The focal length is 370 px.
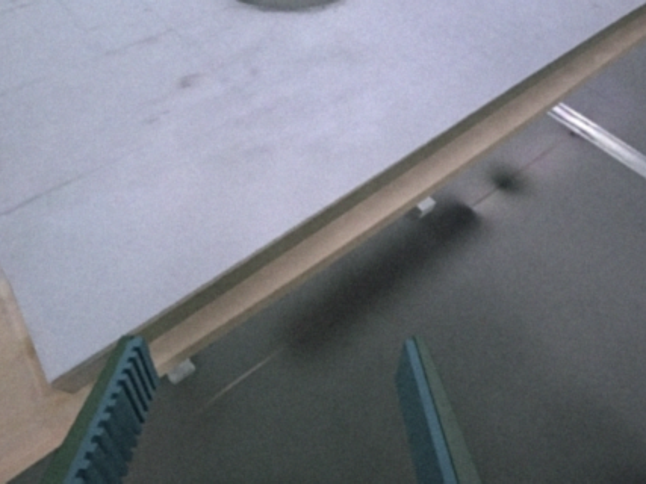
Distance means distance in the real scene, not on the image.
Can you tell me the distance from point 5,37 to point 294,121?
0.959ft

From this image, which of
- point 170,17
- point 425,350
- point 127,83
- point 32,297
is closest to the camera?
point 425,350

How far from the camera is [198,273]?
0.22 metres

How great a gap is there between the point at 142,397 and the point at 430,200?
0.97 m

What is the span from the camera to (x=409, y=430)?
4.66 inches

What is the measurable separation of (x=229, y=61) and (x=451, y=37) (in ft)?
0.68

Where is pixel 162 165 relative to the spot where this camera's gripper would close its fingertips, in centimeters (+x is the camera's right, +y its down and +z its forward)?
(-9.7, -9.5, 13.0)

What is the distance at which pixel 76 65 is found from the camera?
1.023ft

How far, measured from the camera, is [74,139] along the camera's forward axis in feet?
0.88

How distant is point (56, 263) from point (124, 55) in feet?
0.69

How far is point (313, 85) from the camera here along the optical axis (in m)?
0.31

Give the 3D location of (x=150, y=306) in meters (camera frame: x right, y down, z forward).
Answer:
(-0.097, 0.036, 0.204)

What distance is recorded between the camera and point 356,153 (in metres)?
0.27

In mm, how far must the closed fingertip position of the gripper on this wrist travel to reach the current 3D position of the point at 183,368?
713

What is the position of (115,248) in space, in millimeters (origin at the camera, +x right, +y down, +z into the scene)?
(-127, 4, 222)

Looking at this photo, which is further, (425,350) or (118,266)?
(118,266)

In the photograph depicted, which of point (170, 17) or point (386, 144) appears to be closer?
point (386, 144)

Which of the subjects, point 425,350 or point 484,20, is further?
point 484,20

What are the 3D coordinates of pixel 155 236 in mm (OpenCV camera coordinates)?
(-105, -3, 228)

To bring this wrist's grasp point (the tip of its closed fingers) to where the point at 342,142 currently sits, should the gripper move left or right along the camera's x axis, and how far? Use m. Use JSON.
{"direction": "right", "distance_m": 0.031}

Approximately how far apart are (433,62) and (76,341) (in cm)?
34.0

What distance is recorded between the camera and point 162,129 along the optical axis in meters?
0.28

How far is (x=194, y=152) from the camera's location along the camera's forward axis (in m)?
0.27

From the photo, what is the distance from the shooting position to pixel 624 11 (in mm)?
388

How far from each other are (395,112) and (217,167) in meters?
0.14

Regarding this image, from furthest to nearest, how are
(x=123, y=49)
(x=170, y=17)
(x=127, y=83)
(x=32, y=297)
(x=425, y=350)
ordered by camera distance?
1. (x=170, y=17)
2. (x=123, y=49)
3. (x=127, y=83)
4. (x=32, y=297)
5. (x=425, y=350)

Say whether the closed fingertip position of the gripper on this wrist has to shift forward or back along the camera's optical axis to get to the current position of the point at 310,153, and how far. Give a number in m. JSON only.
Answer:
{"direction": "forward", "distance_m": 0.142}
